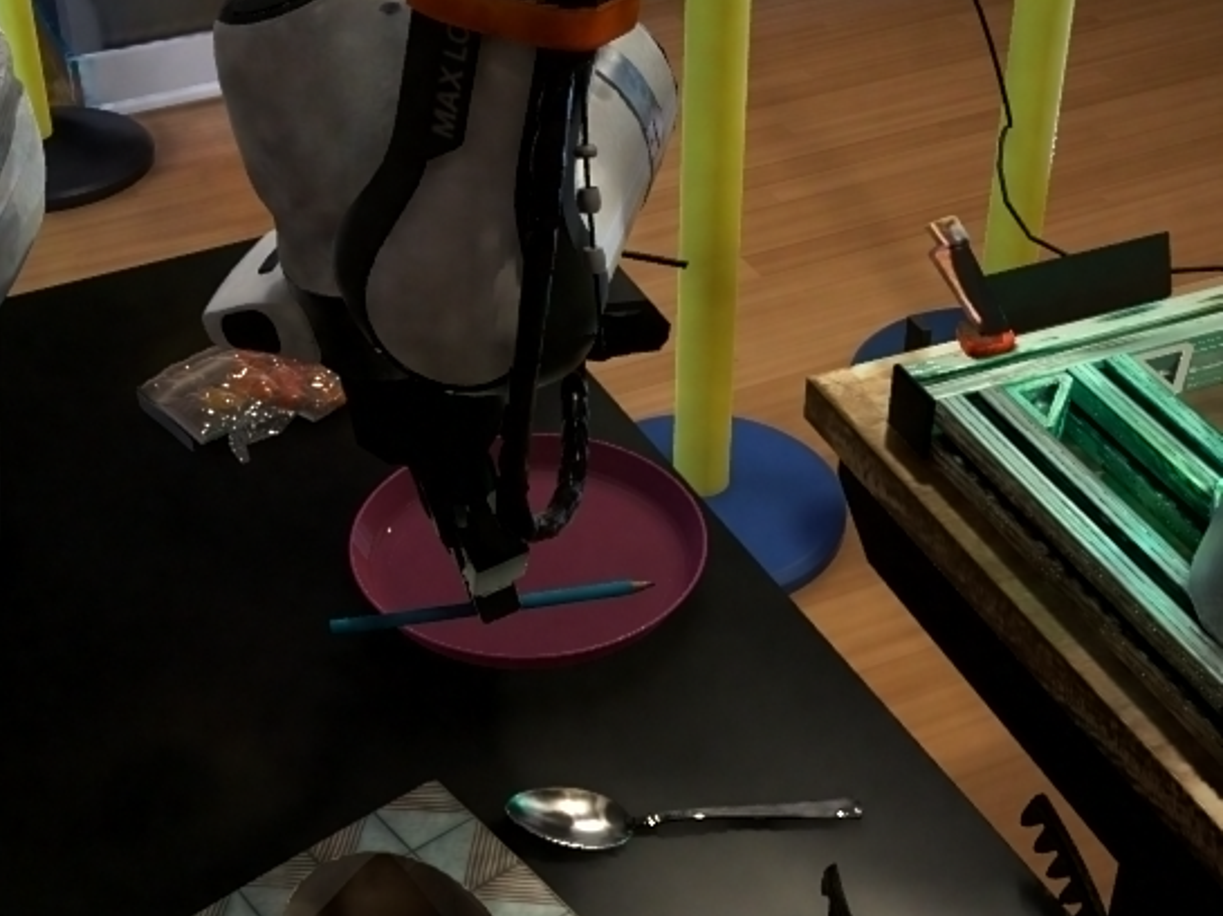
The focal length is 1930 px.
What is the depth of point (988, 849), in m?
0.86
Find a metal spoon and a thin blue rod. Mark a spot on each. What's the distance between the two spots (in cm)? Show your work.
Metal spoon: at (607, 818), depth ≈ 87.6 cm
Thin blue rod: at (440, 616), depth ≈ 95.7 cm
Difference across the image ≈ 11.3 cm
Depth difference = 95.7 − 87.6 = 8.1 cm
Total distance = √(difference across the image² + depth difference²) = √(11.3² + 8.1²) = 13.9 cm
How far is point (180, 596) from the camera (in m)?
1.02
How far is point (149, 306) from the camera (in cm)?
126.1
